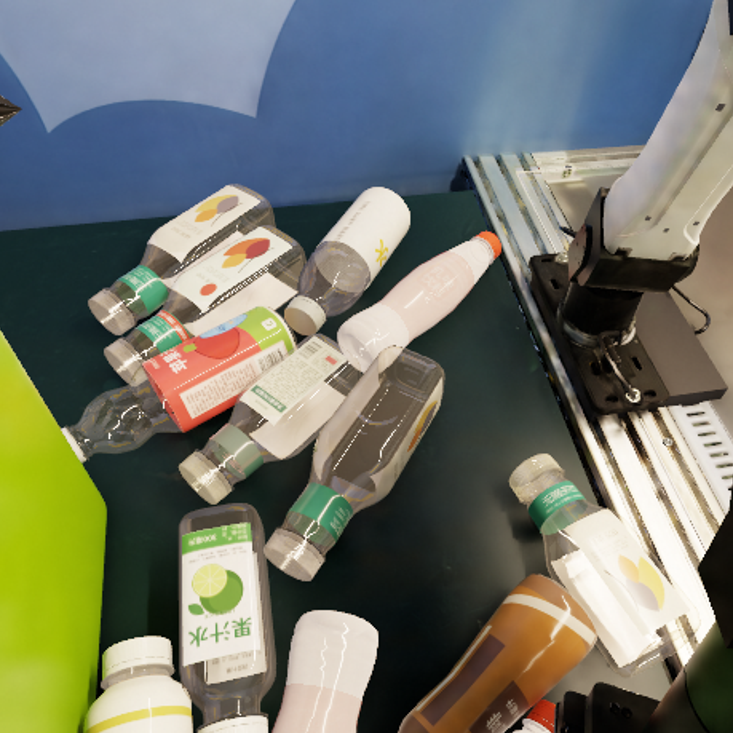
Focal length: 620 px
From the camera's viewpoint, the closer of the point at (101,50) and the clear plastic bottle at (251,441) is the clear plastic bottle at (251,441).
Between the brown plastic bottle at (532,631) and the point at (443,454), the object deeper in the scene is the point at (443,454).
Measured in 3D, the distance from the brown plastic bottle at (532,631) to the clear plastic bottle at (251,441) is 24 centimetres.
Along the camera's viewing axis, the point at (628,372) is 54 centimetres out.
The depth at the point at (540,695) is 37 centimetres.
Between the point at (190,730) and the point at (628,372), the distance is 44 centimetres.
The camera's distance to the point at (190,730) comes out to 37 centimetres.
